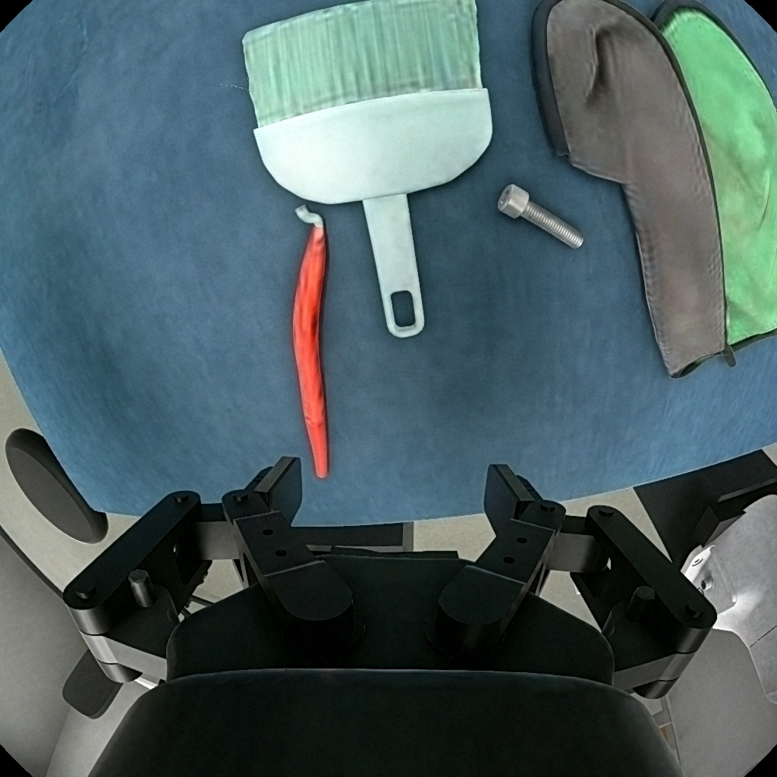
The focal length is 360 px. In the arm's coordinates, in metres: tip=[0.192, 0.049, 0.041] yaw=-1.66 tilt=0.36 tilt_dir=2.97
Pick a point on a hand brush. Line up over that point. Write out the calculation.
Hand brush: pixel (324, 103)
Where the gripper would land: (400, 381)
Offset right in the image ≈ -0.042 m
Offset up in the image ≈ 0.159 m
Image right, in the arm's axes = (cos(yaw), sin(yaw)) = (cos(-1.66), sin(-1.66)) = (-0.089, -0.996)
Image up, in the arm's axes = (-sin(yaw), cos(yaw)) = (0.996, -0.089)
Move = offset right · image right + offset up · image up = -0.042 · (-0.089, -0.996) + 0.159 · (0.996, -0.089) = (0.162, 0.028) m
Target = tip + move = (0.192, 0.049) + (0.162, 0.028) = (0.354, 0.077) m
Length of the move = √(0.162² + 0.028²) = 0.164 m
Already lined up (within 0.02 m)? 0.164 ≥ 0.02, so no
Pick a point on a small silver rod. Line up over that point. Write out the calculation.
Small silver rod: pixel (540, 217)
Where the gripper would land: (400, 381)
Offset right in the image ≈ 0.068 m
Offset up in the image ≈ 0.106 m
Image right, in the arm's axes = (cos(yaw), sin(yaw)) = (cos(-1.66), sin(-1.66)) = (-0.089, -0.996)
Image up, in the arm's axes = (-sin(yaw), cos(yaw)) = (0.996, -0.089)
Move = offset right · image right + offset up · image up = 0.068 · (-0.089, -0.996) + 0.106 · (0.996, -0.089) = (0.100, -0.077) m
Target = tip + move = (0.192, 0.049) + (0.100, -0.077) = (0.292, -0.028) m
Length of the move = √(0.100² + (-0.077)²) = 0.126 m
Already lined up (within 0.02 m)? 0.126 ≥ 0.02, so no
